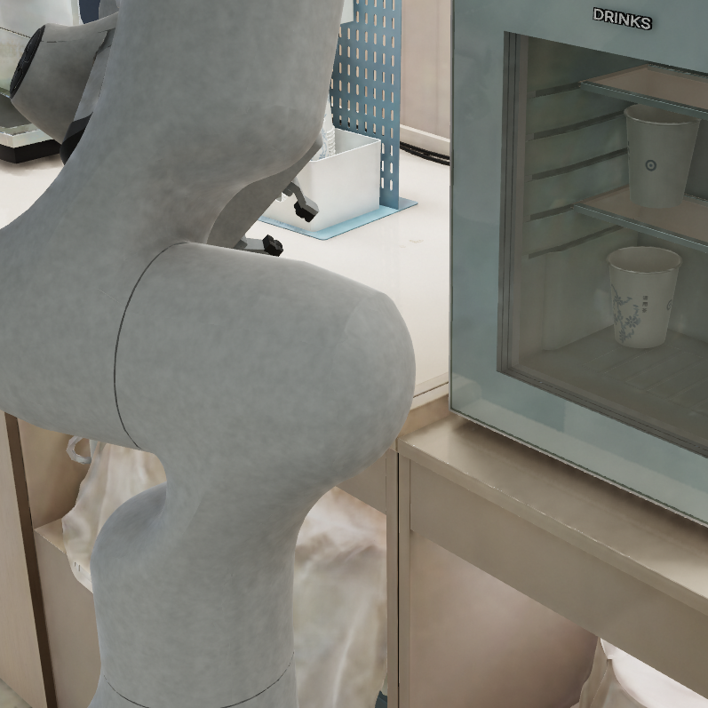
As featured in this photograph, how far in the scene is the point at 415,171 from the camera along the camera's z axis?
2112 millimetres

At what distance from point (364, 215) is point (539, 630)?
0.63 metres

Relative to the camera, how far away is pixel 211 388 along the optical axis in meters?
0.66

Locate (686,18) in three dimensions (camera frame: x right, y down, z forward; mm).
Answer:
(248, -251, 1039)

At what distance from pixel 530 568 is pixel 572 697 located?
52.3 cm

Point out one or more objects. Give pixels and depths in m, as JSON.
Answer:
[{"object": "mini fridge", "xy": [652, 84], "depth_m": 1.081}, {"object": "storage organizer", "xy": [350, 174], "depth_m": 1.884}]

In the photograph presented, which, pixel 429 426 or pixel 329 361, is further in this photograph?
pixel 429 426

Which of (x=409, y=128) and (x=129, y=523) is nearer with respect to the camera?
(x=129, y=523)

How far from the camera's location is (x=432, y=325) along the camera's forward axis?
62.97 inches

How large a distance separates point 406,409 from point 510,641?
3.233 ft

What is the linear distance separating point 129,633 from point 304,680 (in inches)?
39.65

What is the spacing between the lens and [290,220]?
1.89 metres

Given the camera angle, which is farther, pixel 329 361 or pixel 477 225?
pixel 477 225

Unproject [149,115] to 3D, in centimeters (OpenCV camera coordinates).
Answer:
(-9.7, -11.3, 67.6)

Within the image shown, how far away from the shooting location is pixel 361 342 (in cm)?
65.3

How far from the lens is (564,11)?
1.12 metres

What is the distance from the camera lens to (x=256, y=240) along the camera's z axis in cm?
134.7

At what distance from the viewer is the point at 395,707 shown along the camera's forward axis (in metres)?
1.54
